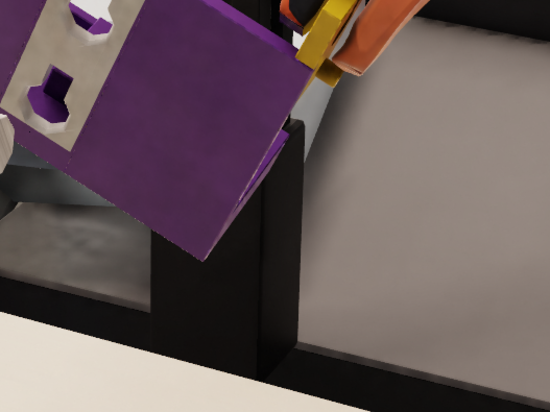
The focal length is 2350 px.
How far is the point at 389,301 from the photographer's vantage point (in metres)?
0.93

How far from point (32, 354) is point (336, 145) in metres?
0.38

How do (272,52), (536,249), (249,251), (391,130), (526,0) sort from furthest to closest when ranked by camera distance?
(526,0) → (391,130) → (536,249) → (249,251) → (272,52)

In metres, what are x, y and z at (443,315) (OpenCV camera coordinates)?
(0.066, 0.043, 0.918)

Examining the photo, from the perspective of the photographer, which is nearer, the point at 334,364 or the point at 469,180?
the point at 334,364

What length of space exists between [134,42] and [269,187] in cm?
30.7

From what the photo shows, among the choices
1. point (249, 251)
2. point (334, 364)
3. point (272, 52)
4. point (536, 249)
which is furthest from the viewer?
point (536, 249)

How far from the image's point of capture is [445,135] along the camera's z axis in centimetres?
107.1

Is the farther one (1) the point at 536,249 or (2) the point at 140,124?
(1) the point at 536,249

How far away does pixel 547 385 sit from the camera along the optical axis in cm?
87.2

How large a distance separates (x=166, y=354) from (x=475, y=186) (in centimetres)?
20.9

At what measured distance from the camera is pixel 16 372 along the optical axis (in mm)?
693

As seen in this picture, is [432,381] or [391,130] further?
[391,130]

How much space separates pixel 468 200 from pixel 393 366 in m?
0.15

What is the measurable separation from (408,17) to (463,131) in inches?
22.05

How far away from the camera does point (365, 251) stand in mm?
965

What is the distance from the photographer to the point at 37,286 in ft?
3.09

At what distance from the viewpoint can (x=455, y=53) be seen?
115.9cm

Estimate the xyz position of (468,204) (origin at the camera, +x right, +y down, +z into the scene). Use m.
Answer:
(0.083, 0.000, 1.007)

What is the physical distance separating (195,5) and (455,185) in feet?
1.71

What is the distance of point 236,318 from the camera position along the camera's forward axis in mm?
851

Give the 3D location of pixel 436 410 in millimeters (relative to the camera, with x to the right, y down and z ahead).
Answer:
(61, 77, 884)

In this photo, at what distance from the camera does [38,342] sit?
70.9 centimetres
